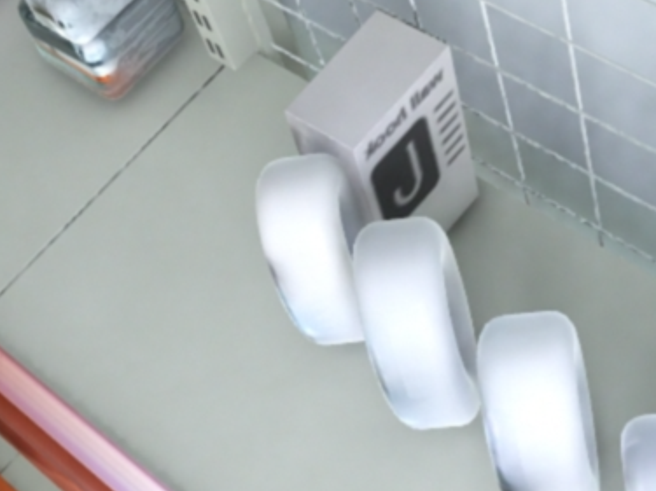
What depth would a depth sensor at the camera report for the surface at x=362, y=86? Answer in a sentence.
From the lens, the surface at x=362, y=86 is about 856 millimeters away.
What is the depth value of the grey translucent container seen at x=147, y=18? Answer in a sentence.
Along the camera's viewing axis, the grey translucent container seen at x=147, y=18 is 1078 millimeters out.
Is the glossy white ring seen at x=399, y=290 or is the white printed box seen at x=413, y=151 the farther one from the camera? Answer in a sentence.
Of the glossy white ring seen at x=399, y=290 and the white printed box seen at x=413, y=151, the one with the larger depth is the white printed box.
Tell me how far into the scene the surface at x=578, y=362 sits, measured from the camera. Tell me briefly.
The depth of the surface at x=578, y=362 is 793 millimeters.
Which is closer: the surface at x=417, y=385, the surface at x=114, y=41? Answer in a sentence.
Of the surface at x=417, y=385 and the surface at x=114, y=41, the lower depth value goes to the surface at x=417, y=385.
The surface at x=551, y=481 — depth? Answer in a sentence.
The range from the camera to the surface at x=551, y=481 is 751 millimeters.
Guess how far the surface at x=307, y=247 is from the lens. Answer in a sentence.
From the viewpoint of this photo, the surface at x=307, y=247 is 813 millimeters away.
